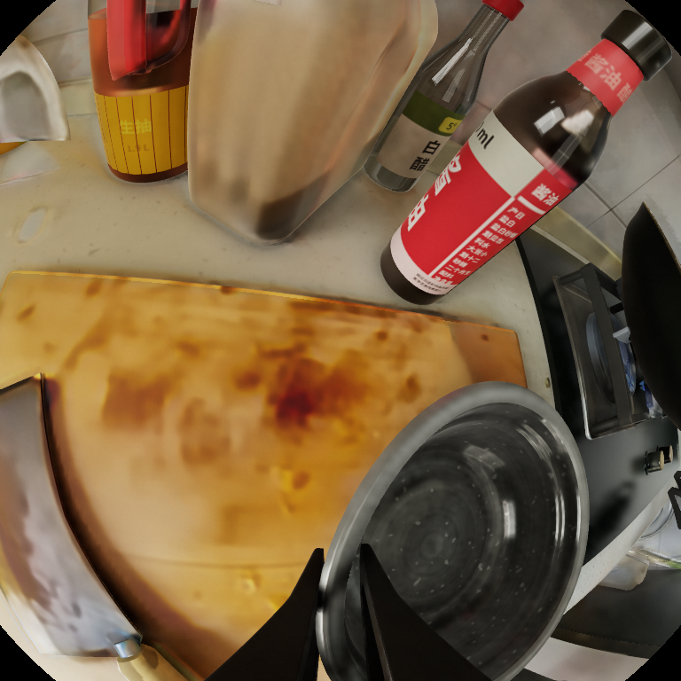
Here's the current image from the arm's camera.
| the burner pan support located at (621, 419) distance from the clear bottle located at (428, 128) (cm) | 35.0 |
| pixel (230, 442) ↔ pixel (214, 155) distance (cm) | 16.5 |
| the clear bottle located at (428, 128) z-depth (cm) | 21.0 |
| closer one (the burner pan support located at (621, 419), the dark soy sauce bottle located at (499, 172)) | dark soy sauce bottle |
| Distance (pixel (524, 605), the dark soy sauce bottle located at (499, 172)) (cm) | 25.0 |
